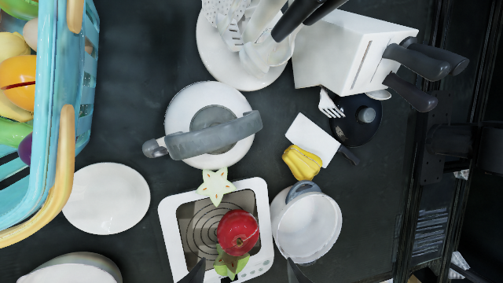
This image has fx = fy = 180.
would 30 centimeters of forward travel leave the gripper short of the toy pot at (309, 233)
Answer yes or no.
no
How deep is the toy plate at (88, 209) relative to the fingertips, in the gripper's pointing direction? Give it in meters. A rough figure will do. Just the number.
0.07
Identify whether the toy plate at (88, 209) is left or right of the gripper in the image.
left
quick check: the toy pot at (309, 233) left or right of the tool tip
right
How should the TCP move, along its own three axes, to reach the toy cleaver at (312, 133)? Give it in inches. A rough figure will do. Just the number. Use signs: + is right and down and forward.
[4, -6, 5]
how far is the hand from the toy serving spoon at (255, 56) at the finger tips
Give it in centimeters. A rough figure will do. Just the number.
21
